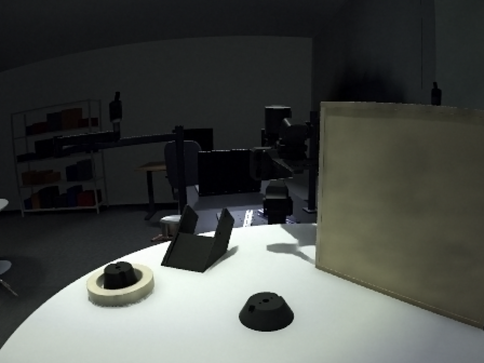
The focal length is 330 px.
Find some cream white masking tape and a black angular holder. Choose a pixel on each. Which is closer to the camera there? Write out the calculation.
Cream white masking tape: at (146, 272), depth ≈ 50.2 cm
Black angular holder: at (198, 254), depth ≈ 57.1 cm
Compare the depths: 50.2 < 57.1
Closer: cream white masking tape
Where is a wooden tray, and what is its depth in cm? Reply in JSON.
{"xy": [444, 242], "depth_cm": 40.1}
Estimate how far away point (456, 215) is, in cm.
38.2
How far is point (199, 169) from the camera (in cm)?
160.7
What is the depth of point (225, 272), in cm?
55.3
